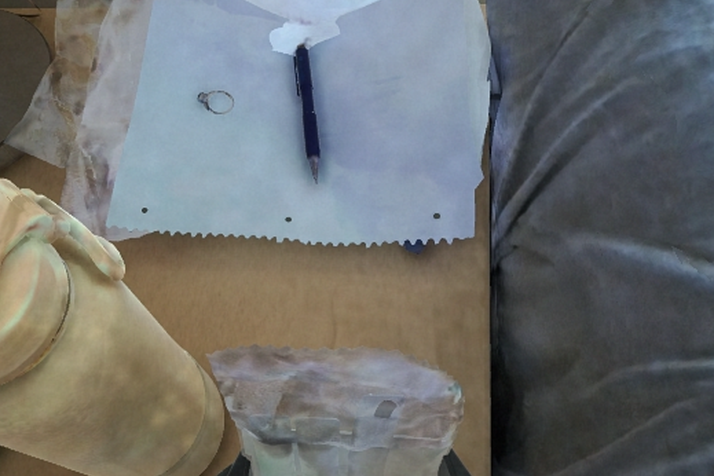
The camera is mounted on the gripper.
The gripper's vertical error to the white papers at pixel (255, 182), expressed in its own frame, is 0.023m up.
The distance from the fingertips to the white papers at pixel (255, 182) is 0.357m.
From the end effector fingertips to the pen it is 0.375m.
